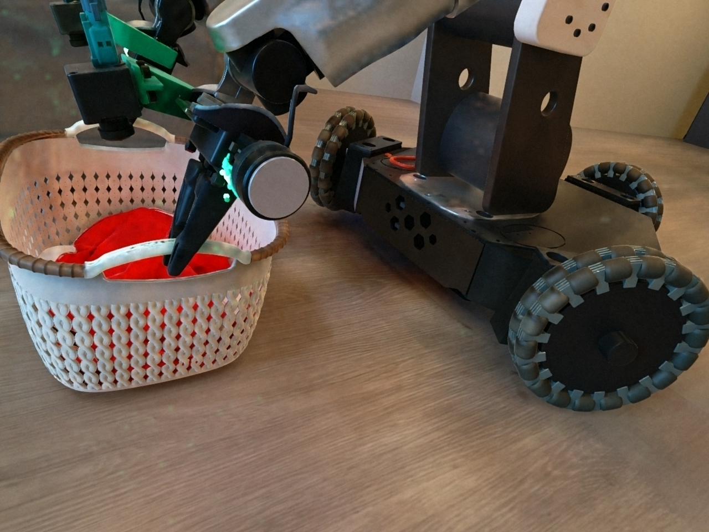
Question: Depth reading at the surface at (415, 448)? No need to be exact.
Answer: 17 inches.

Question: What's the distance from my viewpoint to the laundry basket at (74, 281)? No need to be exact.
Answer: 12 inches.

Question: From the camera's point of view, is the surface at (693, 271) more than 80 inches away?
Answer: Nope.

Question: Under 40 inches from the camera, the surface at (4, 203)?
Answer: Yep.

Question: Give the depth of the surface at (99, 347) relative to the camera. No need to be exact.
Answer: 14 inches.

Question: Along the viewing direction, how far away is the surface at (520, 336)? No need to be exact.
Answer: 18 inches.

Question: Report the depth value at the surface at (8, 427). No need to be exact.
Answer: 14 inches.

